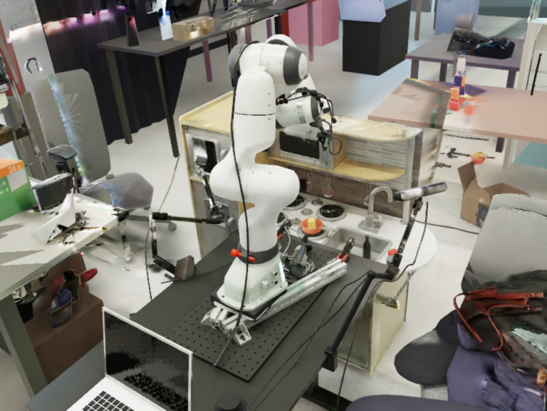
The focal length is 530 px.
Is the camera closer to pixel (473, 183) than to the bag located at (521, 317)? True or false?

False

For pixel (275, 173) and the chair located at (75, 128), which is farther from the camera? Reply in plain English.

The chair located at (75, 128) is more distant.

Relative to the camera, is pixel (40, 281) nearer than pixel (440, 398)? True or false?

False

